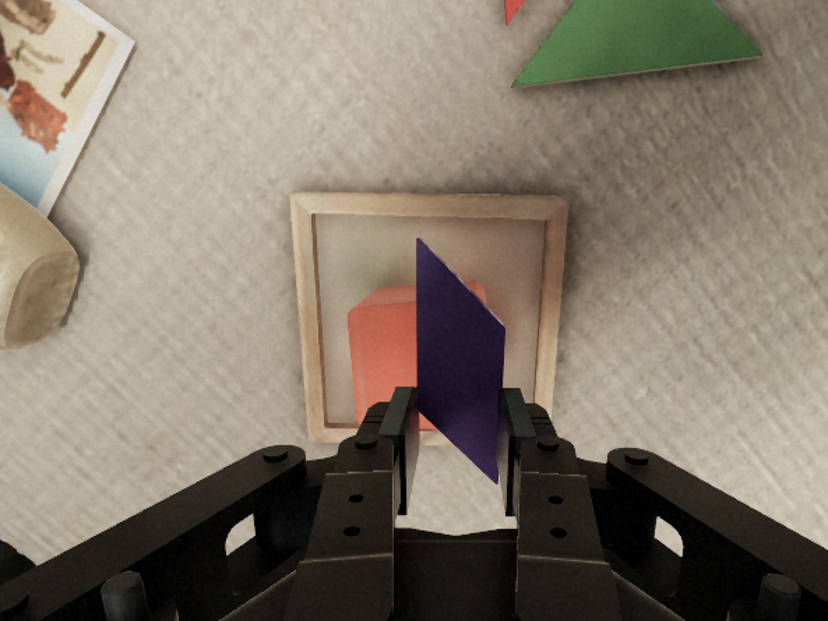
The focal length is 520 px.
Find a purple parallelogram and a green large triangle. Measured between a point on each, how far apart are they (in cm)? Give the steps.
Purple parallelogram: at (448, 343), depth ≈ 15.0 cm
Green large triangle: at (663, 17), depth ≈ 20.7 cm
Offset across the image ≈ 15.5 cm
Depth offset = 20.7 - 15.0 = 5.7 cm
Total distance = sqrt(offset across the image^2 + depth offset^2) = sqrt(15.5^2 + 5.7^2) = 16.5 cm
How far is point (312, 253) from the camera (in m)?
0.234
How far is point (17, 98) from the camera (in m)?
0.223
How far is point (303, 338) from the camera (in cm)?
24.6
